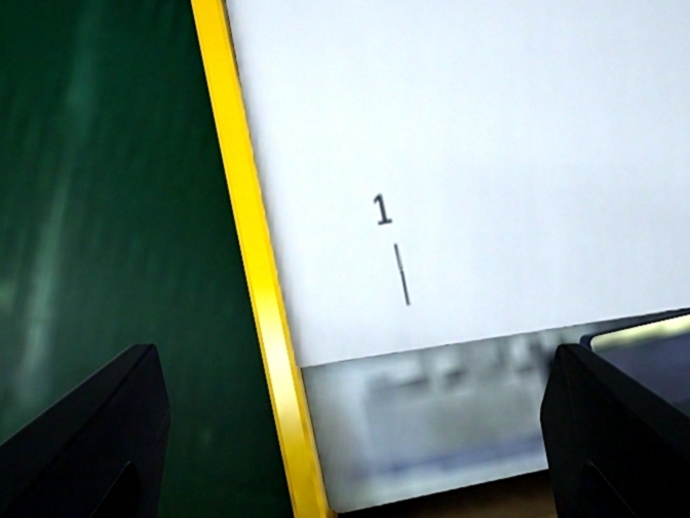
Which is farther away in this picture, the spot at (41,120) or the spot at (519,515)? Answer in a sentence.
The spot at (41,120) is farther.

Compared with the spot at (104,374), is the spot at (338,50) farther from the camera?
yes

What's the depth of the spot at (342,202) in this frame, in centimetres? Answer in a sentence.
It's roughly 14.1 cm from the lens.

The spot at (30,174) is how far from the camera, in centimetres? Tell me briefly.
Approximately 18.5 cm.

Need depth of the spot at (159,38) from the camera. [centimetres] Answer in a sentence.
The spot at (159,38) sits about 19.0 cm away.

